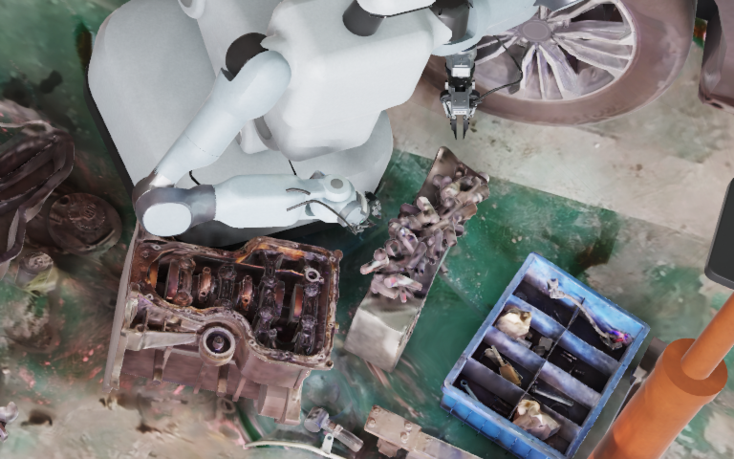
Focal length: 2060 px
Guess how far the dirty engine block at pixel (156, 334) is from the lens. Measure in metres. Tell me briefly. Looks like 4.12 meters.
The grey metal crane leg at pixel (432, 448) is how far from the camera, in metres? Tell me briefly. Looks like 4.36 meters.
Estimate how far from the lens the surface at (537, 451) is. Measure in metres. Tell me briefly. Somewhere near 4.46 meters.
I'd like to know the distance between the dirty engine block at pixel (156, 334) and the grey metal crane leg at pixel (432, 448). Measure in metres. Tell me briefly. They're about 0.66 meters apart.
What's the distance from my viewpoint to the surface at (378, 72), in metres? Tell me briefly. 4.02 meters, roughly.
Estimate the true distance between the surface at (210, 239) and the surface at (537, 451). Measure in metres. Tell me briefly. About 0.84 meters apart.
